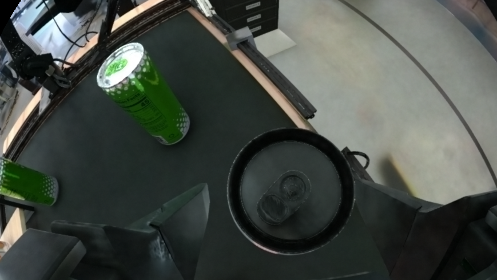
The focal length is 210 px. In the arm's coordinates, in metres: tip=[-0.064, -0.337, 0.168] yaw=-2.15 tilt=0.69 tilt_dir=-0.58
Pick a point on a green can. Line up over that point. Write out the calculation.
Green can: at (146, 106)
Where the gripper would land: (275, 208)
Offset right in the picture ≈ -0.119 m
Offset up in the picture ≈ 0.089 m
Picture right, in the arm's axes = (cos(yaw), sin(yaw)) = (cos(-2.15), sin(-2.15)) = (-0.547, -0.837)
Picture up, in the arm's axes = (-sin(yaw), cos(yaw)) = (0.837, -0.547)
Move = offset right · picture right + offset up · picture up = -0.119 · (-0.547, -0.837) + 0.089 · (0.837, -0.547) = (0.140, 0.051) m
Goal = tip + move = (-0.064, -0.337) + (0.140, 0.051) = (0.076, -0.286) m
Length of the move = √(0.140² + 0.051²) = 0.149 m
Lined up already (within 0.02 m)? 0.149 ≥ 0.02, so no
